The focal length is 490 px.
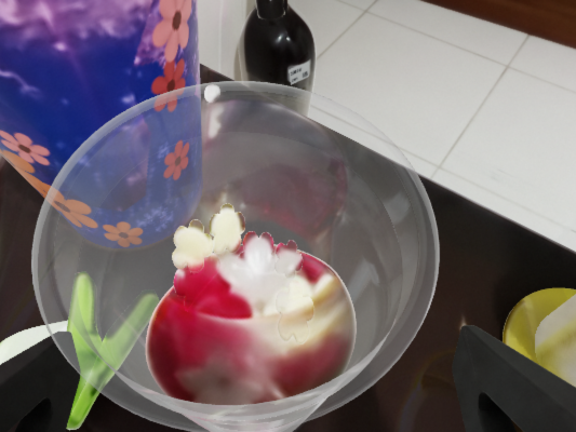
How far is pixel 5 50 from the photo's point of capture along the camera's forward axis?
0.103 meters

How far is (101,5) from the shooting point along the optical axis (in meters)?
0.103

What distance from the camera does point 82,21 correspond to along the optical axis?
10.4 centimetres

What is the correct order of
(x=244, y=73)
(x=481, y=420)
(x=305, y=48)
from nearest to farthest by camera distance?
(x=481, y=420)
(x=305, y=48)
(x=244, y=73)

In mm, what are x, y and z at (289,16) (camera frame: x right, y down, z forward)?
(1, -342, 840)

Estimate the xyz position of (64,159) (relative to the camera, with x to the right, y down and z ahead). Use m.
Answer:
(-0.064, -0.016, 0.140)

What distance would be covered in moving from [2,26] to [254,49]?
797 mm

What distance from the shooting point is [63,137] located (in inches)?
5.15

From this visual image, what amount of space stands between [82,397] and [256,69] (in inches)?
30.99

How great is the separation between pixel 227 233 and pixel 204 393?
4.0 cm

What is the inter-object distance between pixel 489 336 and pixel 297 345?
42 millimetres

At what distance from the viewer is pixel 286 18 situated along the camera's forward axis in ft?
2.743

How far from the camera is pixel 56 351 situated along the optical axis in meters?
0.104

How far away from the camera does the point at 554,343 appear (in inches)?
6.44

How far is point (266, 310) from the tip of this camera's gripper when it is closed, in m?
0.009

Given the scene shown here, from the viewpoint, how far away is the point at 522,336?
0.179 m

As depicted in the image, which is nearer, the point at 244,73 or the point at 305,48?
the point at 305,48

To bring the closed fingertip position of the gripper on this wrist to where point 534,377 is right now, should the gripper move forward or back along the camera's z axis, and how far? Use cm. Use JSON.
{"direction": "back", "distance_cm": 3.0}

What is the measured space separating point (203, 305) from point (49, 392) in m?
0.038

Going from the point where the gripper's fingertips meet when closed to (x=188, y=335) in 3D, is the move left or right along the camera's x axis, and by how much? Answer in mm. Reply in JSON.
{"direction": "left", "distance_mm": 19}

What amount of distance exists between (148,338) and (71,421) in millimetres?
57

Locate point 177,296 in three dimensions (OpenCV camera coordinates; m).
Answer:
(-0.028, 0.021, 0.125)

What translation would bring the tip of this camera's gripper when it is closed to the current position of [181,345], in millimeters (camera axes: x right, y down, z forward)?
(-20, 0, 2)

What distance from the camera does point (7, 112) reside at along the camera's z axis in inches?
4.75

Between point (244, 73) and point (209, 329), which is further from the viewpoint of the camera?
point (244, 73)

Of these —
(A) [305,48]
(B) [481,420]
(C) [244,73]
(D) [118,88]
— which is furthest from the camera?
(C) [244,73]
